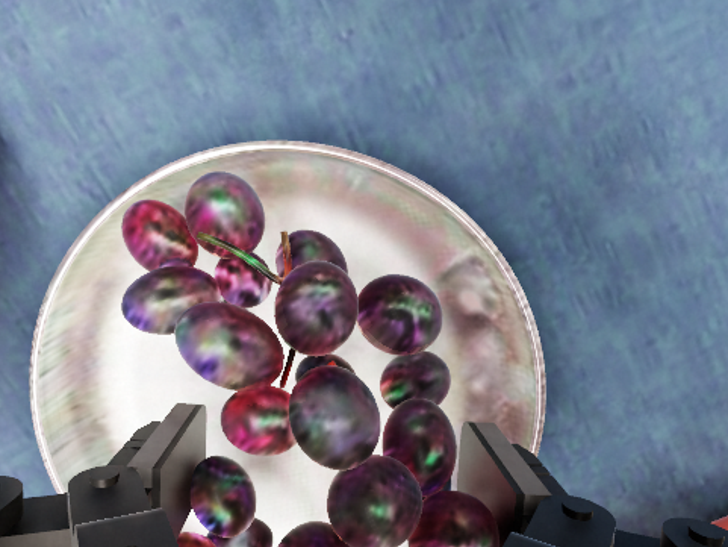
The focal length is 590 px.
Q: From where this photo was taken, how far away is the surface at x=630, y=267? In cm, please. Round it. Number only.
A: 17
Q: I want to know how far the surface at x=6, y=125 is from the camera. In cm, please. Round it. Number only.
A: 16
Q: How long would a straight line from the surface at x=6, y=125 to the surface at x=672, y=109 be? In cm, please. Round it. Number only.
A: 18
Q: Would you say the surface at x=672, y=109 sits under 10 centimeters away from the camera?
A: Nope.
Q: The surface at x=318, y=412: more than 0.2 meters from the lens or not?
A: Nope.
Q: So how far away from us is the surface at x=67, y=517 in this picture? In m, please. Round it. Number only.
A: 0.10
